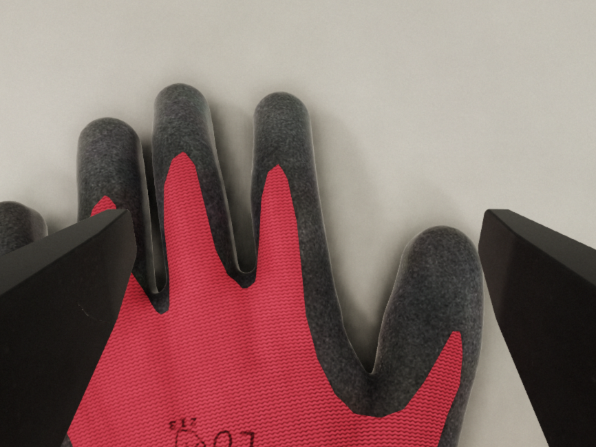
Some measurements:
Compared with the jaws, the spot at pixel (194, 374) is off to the left.
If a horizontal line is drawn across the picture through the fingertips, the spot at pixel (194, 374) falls below it.
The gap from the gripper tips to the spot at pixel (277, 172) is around 6.2 centimeters.
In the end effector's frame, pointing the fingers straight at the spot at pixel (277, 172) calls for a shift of 0.9 centimeters to the left and 1.1 centimeters down.
